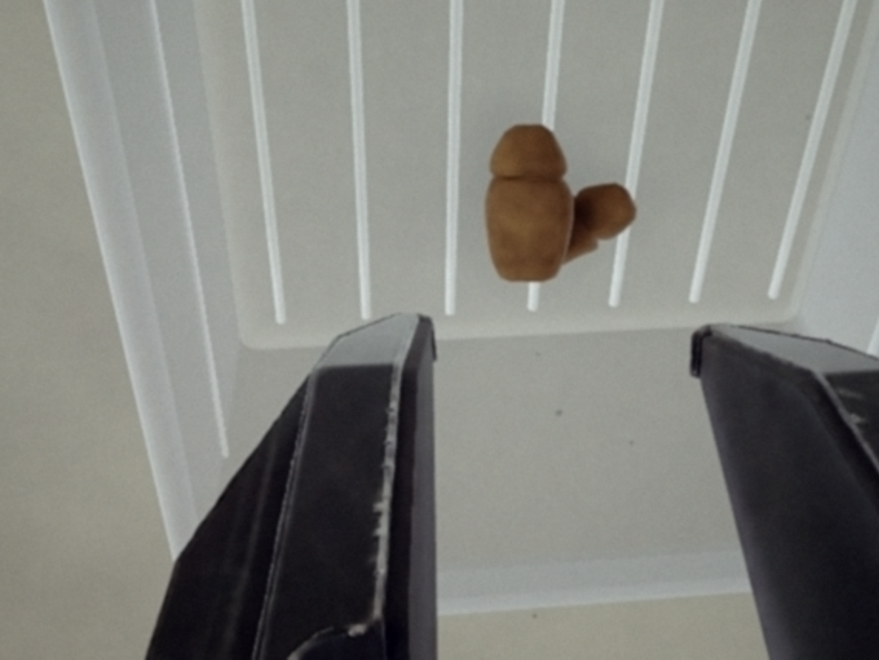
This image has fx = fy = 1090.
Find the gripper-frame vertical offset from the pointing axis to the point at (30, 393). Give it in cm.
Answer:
3.9 centimetres down
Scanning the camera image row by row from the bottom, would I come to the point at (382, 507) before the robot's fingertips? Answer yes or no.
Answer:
Yes
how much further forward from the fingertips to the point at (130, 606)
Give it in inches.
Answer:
2.5 inches
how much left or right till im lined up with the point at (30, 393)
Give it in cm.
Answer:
7.7 centimetres to the left
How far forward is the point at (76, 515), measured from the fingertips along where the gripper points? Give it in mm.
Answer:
57 millimetres
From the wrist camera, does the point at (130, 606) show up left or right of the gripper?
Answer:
Left
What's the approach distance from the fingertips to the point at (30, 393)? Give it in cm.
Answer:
5.1 centimetres
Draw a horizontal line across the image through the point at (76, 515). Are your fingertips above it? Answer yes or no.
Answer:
Yes
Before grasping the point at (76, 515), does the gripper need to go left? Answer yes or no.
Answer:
Yes
